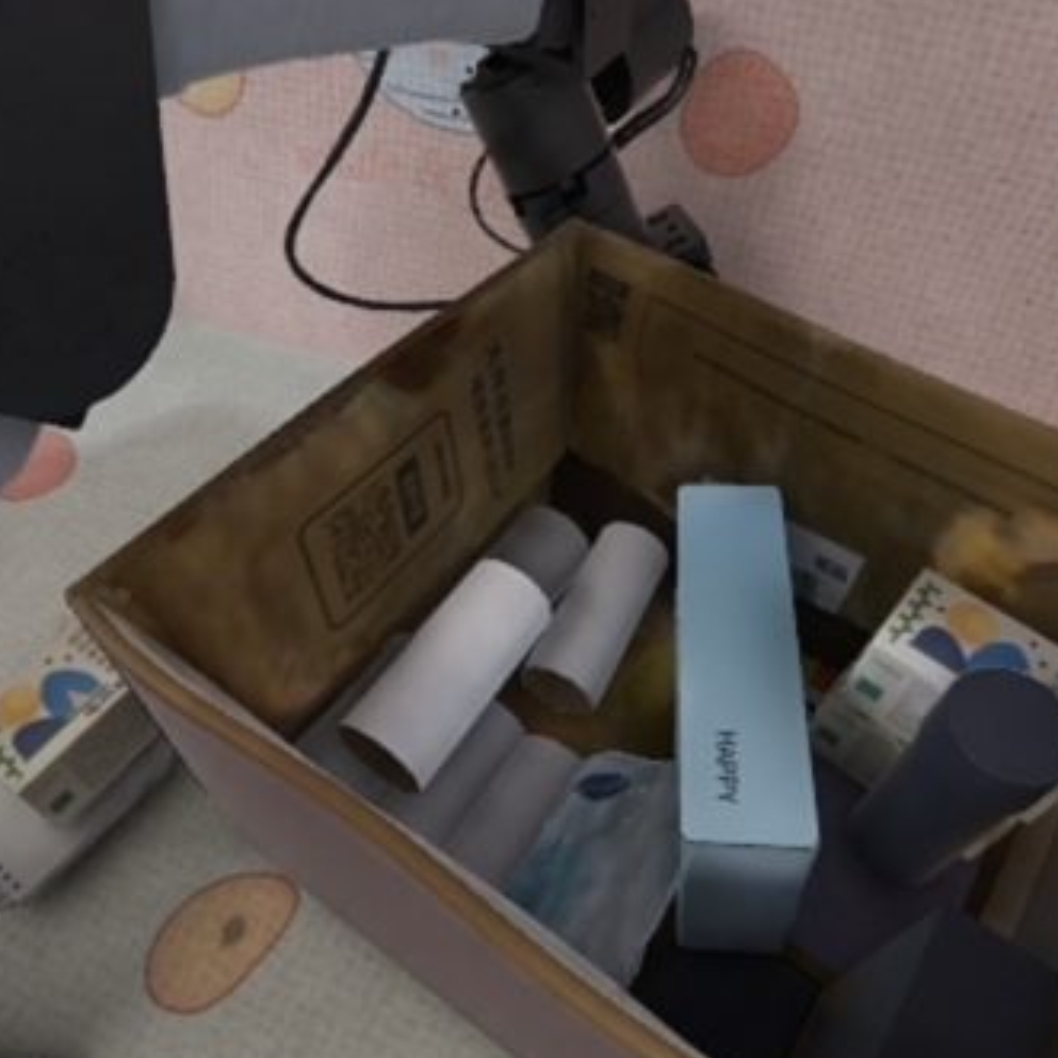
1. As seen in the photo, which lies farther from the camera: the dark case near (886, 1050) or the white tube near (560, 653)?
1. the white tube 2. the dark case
1.
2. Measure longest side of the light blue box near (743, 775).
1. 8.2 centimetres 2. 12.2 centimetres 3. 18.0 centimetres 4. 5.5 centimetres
3.
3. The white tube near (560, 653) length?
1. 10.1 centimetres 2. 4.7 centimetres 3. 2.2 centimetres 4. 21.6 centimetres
1.
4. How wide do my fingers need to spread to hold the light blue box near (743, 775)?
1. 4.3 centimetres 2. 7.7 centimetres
1.
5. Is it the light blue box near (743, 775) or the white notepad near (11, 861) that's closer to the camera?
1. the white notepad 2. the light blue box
2.
